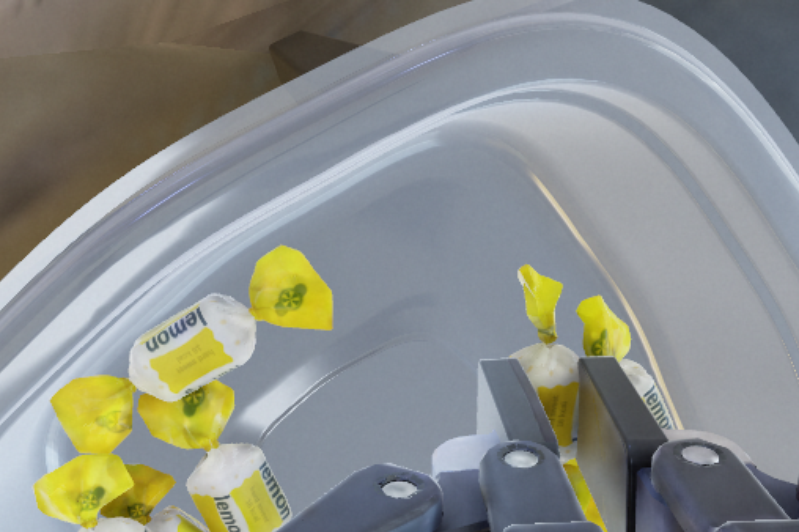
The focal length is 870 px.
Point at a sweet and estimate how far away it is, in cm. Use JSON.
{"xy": [169, 375], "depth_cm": 17.0}
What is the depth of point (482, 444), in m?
0.14
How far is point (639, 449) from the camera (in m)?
0.13
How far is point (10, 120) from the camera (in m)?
0.85
